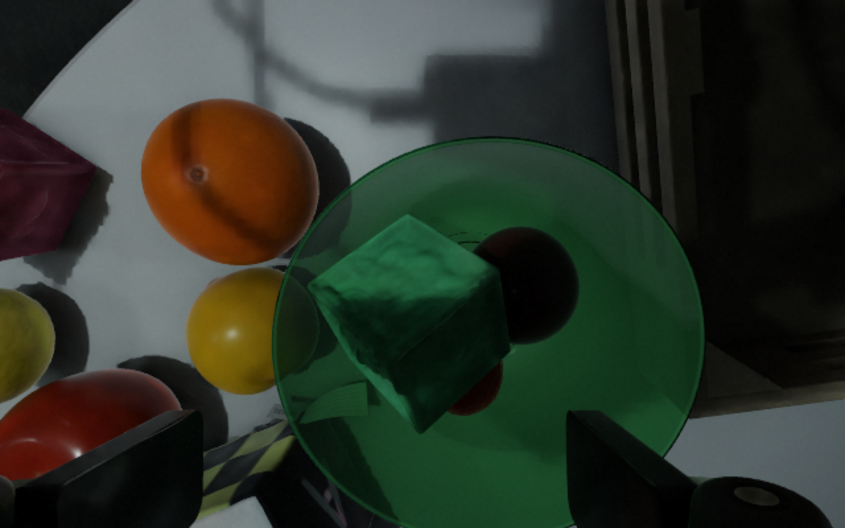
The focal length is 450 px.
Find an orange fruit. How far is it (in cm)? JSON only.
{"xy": [240, 210], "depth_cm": 17.2}
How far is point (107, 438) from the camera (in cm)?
19.4
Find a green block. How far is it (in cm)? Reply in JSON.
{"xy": [435, 339], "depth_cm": 16.1}
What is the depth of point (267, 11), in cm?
22.0
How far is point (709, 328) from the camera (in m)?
0.236
